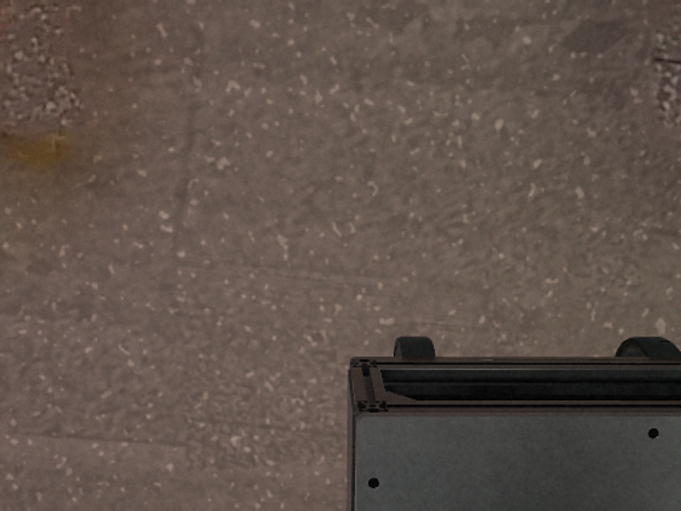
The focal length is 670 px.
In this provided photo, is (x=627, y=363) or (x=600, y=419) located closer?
(x=600, y=419)

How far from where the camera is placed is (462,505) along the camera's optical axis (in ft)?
1.921

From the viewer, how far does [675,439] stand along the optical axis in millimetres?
581

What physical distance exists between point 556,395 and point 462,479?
0.215 m

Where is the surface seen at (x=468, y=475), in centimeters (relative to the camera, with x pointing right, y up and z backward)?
(11.1, -19.1, -58.2)

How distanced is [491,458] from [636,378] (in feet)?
0.787

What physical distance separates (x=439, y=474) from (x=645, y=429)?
0.182 metres

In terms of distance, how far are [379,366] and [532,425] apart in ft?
0.603

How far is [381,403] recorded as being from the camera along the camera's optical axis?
1.978 feet

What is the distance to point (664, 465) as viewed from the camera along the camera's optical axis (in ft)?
1.917

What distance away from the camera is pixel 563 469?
583 millimetres

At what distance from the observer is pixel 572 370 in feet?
2.330

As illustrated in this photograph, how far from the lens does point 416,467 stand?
0.580 m

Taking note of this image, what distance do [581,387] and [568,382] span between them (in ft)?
0.048

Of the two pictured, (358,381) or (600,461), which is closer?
(600,461)

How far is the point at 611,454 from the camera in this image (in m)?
0.582

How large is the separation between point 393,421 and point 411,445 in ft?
0.089

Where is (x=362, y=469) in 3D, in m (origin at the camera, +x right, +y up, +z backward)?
(0.019, -0.184, -0.579)

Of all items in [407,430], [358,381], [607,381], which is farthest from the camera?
[607,381]

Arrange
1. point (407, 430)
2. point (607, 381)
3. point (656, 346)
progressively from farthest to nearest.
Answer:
point (656, 346) > point (607, 381) > point (407, 430)

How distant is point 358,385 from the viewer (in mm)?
651

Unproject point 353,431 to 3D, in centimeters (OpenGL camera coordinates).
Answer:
(1.1, -15.7, -60.0)

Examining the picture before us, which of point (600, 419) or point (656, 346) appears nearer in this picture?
point (600, 419)
